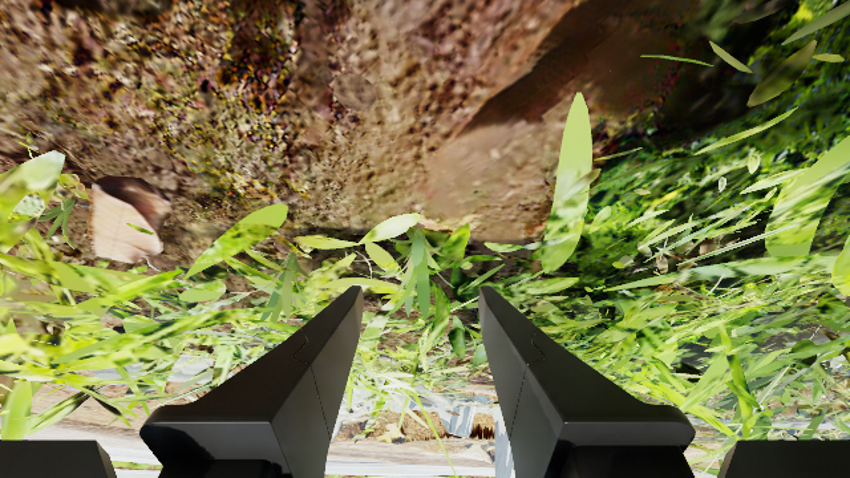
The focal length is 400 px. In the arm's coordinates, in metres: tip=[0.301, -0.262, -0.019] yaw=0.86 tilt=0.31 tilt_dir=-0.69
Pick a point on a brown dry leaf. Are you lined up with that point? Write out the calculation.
Brown dry leaf: pixel (148, 214)
Spot straight below the gripper: (421, 242)
Offset right in the image ≈ -0.119 m
Offset up in the image ≈ 0.003 m
Image right, in the arm's axes = (cos(yaw), sin(yaw)) = (cos(0.86), sin(0.86)) = (0.652, 0.758)
Image up, in the arm's axes = (-sin(yaw), cos(yaw)) = (-0.758, 0.652)
Move = offset right · image right + offset up · image up = -0.119 · (0.652, 0.758) + 0.003 · (-0.758, 0.652) = (-0.080, -0.088) m
New position = tip + move = (0.301, -0.262) + (-0.080, -0.088) = (0.221, -0.350) m
Length of the move = √((-0.080)² + (-0.088)²) = 0.119 m
Lined up (within 0.02 m)? 0.119 ≥ 0.02, so no
